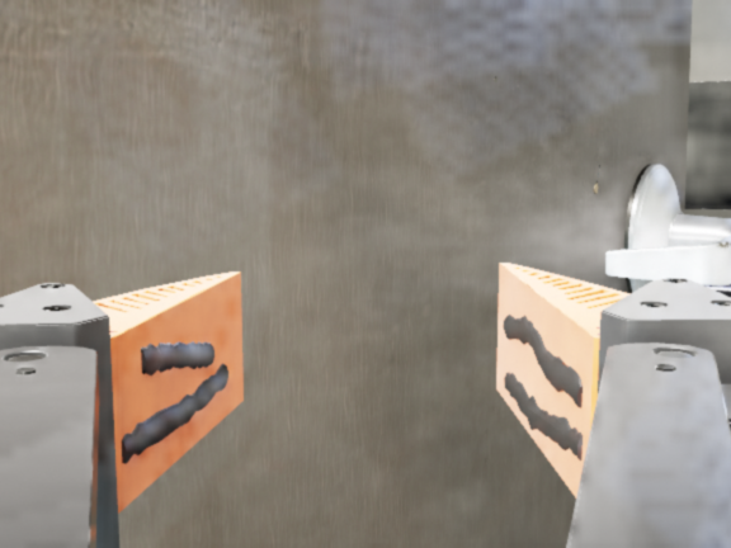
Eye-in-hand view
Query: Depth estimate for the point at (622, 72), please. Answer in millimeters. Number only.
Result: 547
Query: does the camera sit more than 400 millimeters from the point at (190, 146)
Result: no
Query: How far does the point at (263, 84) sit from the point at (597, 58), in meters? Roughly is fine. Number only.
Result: 0.27
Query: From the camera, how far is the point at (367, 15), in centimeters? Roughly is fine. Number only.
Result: 34
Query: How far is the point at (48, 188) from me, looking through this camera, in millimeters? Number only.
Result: 231
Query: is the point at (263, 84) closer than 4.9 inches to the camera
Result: no
